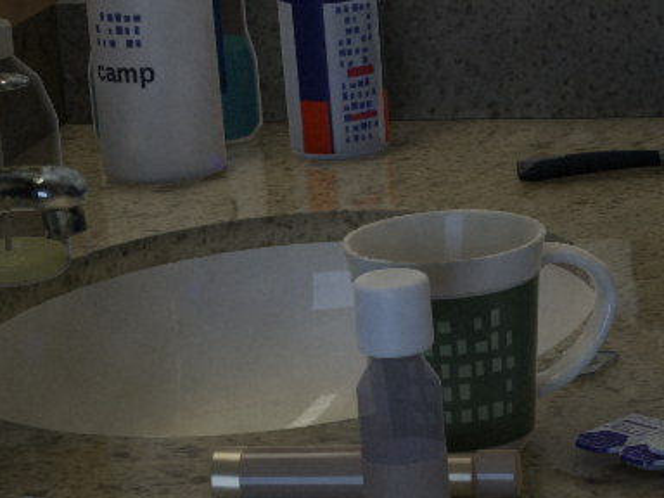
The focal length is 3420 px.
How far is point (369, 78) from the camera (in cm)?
214.2
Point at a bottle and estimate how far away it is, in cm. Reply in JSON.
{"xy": [395, 393], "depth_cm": 143.0}
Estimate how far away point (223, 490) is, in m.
1.513
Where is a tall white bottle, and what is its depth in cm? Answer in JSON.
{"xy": [154, 71], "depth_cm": 210.0}
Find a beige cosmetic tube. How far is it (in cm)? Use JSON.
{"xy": [277, 478], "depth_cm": 150.8}
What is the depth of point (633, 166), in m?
2.066
